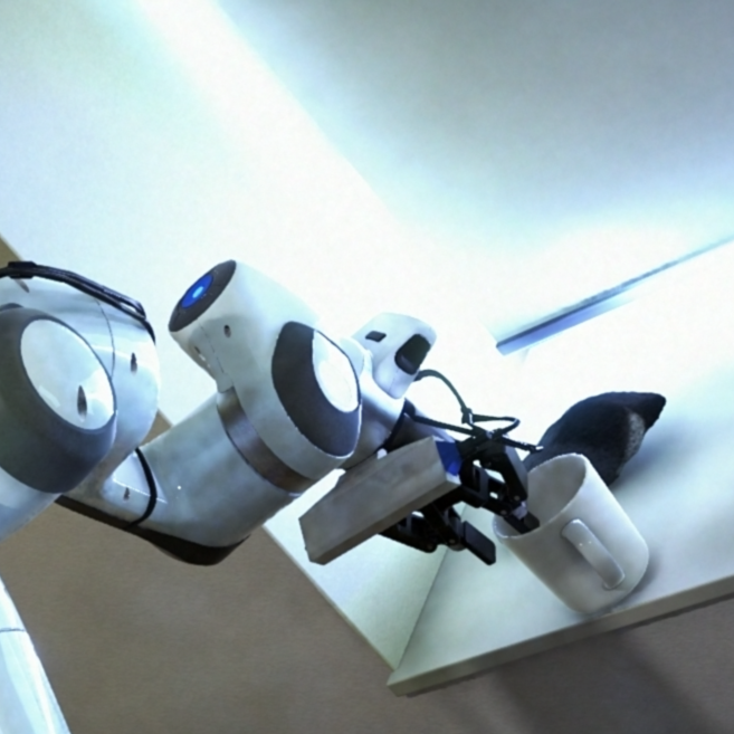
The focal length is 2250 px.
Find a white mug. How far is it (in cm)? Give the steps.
Pixel: (570, 563)
Edges: (535, 575), (613, 497)
Apparent size = √((613 − 535)² + (575 − 497)²) = 110 px
True size ≈ 8.6 cm
Depth = focal length × true size / apparent size = 2250 × 8.6 / 110 = 175.9 cm
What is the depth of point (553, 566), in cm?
173.6
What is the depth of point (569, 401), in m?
2.080
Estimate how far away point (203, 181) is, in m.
1.946
